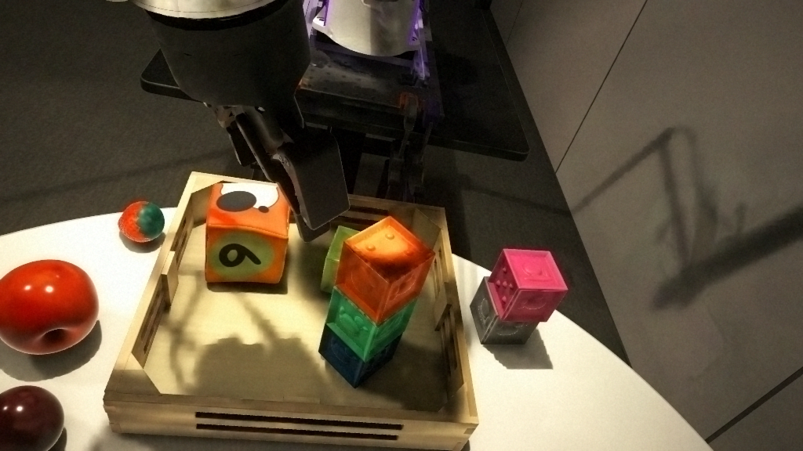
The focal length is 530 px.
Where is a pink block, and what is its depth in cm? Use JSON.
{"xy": [538, 289], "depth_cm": 51.1}
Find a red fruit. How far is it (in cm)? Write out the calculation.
Position in the image: (37, 290)
Edges: (49, 259), (49, 353)
Size in the image = 353 - 259 = 94 px
True size ≈ 7.9 cm
Depth = focal length × true size / size in the image = 530 × 7.9 / 94 = 44.5 cm
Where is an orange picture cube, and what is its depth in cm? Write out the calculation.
Position in the image: (259, 253)
Edges: (246, 281), (249, 183)
Size in the image = √((249 - 246)² + (281 - 183)²) = 98 px
True size ≈ 10.4 cm
Depth = focal length × true size / size in the image = 530 × 10.4 / 98 = 56.2 cm
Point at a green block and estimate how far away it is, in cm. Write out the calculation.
Position in the image: (351, 317)
Edges: (325, 321), (404, 330)
Size in the image = √((404 - 325)² + (330 - 321)²) = 80 px
True size ≈ 7.4 cm
Depth = focal length × true size / size in the image = 530 × 7.4 / 80 = 49.0 cm
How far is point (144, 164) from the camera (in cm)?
173.9
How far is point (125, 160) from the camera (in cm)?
173.5
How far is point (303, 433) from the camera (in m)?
0.449
